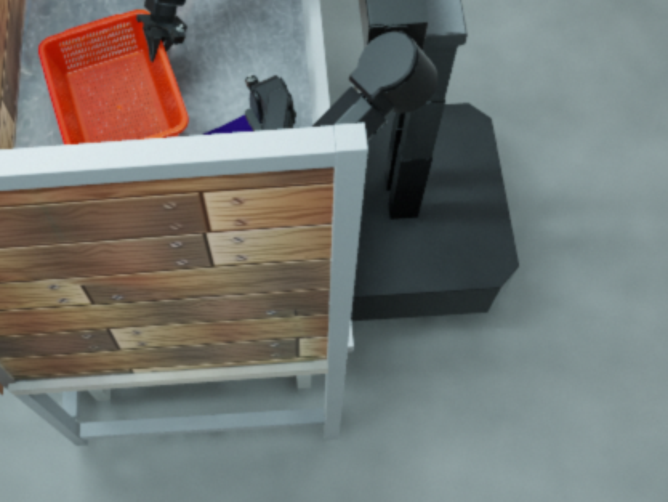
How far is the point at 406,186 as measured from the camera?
243.5 centimetres

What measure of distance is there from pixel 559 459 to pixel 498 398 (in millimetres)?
231

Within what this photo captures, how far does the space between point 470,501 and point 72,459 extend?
3.736 feet

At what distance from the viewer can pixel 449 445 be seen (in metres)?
2.626

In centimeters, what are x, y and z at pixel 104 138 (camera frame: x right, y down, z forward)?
(-53.1, -26.0, 204.0)

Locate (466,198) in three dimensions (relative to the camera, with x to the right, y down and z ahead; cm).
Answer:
(38.5, -15.5, 265.3)

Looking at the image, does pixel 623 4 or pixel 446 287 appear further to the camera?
pixel 623 4

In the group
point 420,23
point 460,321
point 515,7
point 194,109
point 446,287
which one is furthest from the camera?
point 515,7

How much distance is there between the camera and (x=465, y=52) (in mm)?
3158

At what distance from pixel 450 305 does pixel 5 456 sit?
1.374m

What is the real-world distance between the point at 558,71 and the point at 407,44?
1633mm

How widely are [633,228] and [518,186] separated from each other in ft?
1.220

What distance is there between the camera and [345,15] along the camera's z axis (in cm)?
321.3

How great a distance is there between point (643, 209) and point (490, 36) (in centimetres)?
79.4

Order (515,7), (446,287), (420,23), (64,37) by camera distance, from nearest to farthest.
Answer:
(420,23)
(64,37)
(446,287)
(515,7)

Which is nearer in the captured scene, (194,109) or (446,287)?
(194,109)

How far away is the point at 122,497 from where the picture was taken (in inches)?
100.04

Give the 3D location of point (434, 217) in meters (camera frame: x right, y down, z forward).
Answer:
(0.289, -0.098, 2.626)

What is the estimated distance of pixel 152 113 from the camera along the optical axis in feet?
6.789

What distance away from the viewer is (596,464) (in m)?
2.617

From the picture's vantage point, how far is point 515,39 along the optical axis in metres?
3.182

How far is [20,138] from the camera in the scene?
2.126 metres
